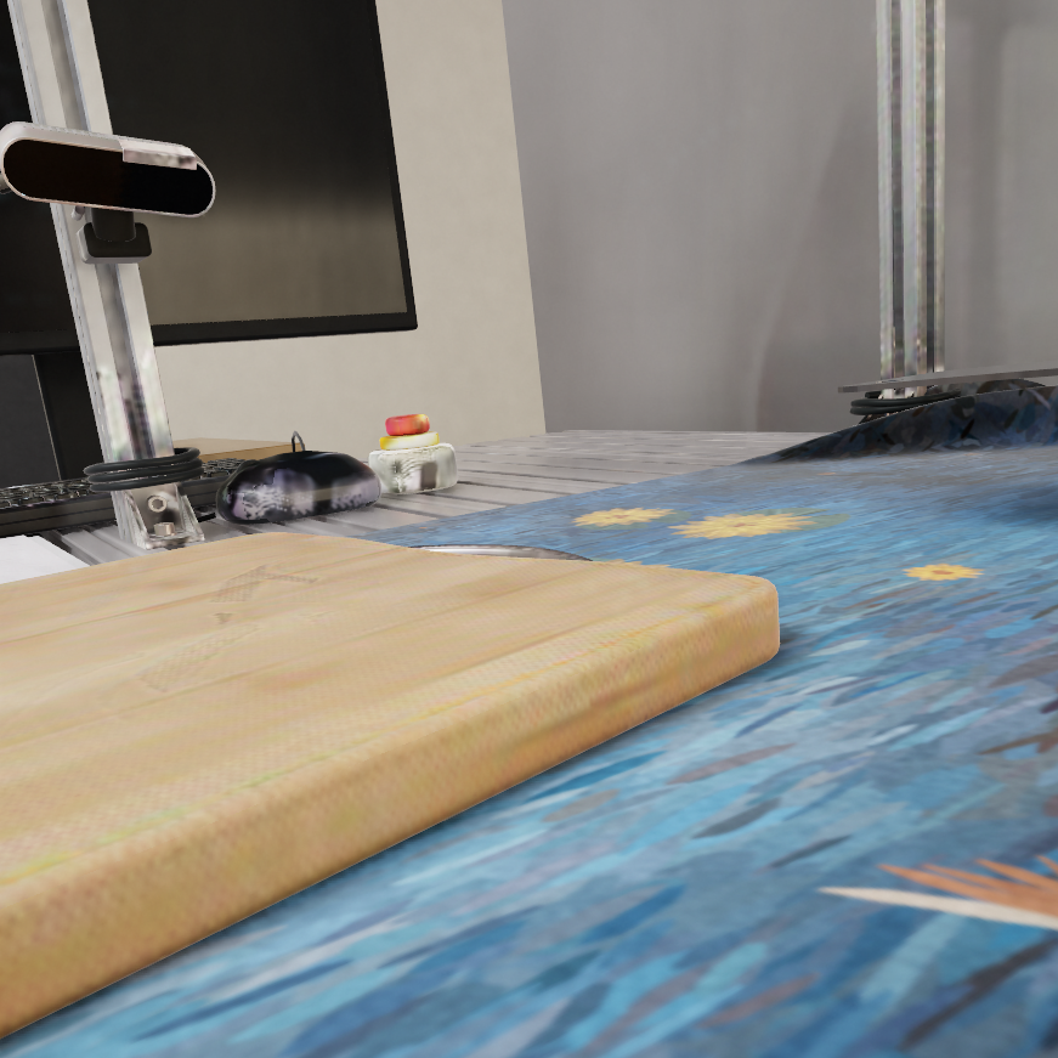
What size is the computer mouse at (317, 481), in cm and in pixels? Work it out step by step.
True span ≈ 8.8 cm
Edge pixels: (216, 497), (376, 472)
Apparent span = √((376 − 216)² + (497 − 472)²) = 162 px
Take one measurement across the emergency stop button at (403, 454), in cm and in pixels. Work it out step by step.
True span ≈ 5.4 cm
Edge pixels: (368, 459), (454, 448)
Apparent span = √((454 − 368)² + (459 − 448)²) = 87 px
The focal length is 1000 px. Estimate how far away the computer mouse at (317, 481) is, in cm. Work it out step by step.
Distance from the camera = focal length × true span ÷ apparent span = 1000 × 8.8 ÷ 162 = 54.3 cm
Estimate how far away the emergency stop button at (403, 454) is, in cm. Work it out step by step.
Distance from the camera = focal length × true span ÷ apparent span = 1000 × 5.4 ÷ 87 = 62.1 cm
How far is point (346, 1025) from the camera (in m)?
0.110
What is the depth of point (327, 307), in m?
0.832
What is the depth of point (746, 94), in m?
0.817
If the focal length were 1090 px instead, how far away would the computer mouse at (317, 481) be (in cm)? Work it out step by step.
Distance from the camera = focal length × true span ÷ apparent span = 1090 × 8.8 ÷ 162 = 59.2 cm
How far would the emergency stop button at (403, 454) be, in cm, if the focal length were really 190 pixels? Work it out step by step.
Distance from the camera = focal length × true span ÷ apparent span = 190 × 5.4 ÷ 87 = 11.8 cm
